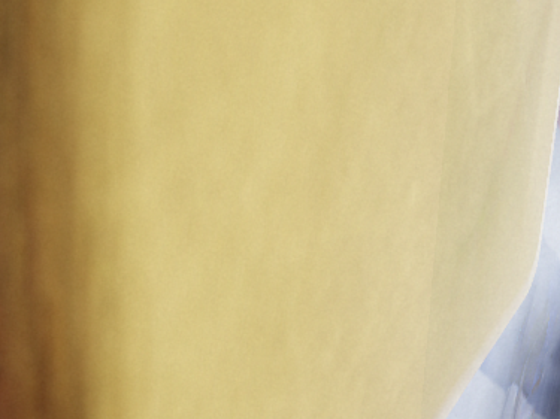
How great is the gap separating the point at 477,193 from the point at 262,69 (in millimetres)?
113

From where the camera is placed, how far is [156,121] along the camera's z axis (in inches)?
3.93

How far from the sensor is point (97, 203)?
0.317 ft

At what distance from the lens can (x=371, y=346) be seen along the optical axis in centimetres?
17.4

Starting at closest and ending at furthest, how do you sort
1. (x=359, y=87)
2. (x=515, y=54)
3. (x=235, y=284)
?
(x=235, y=284)
(x=359, y=87)
(x=515, y=54)

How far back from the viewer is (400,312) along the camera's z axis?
7.29 inches

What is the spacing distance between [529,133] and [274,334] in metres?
0.14

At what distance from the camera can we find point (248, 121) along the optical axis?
11.7cm

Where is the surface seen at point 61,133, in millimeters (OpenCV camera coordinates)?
(-24, -8, 94)

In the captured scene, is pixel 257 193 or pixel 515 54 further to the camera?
pixel 515 54

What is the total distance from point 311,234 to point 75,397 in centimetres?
5.0

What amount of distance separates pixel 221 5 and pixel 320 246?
5.2cm

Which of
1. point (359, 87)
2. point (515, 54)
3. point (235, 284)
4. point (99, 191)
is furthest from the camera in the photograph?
point (515, 54)

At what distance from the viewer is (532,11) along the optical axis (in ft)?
0.75

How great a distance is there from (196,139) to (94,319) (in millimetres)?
26

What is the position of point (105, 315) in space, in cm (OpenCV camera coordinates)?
(-2.1, 1.3, 10.2)

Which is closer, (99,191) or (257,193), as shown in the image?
(99,191)

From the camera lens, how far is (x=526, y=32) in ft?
0.75

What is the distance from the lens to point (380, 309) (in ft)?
0.57

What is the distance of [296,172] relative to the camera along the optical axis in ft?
0.43

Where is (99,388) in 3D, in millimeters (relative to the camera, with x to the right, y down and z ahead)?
(-22, 22, 105)

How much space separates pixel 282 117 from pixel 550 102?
16.4cm
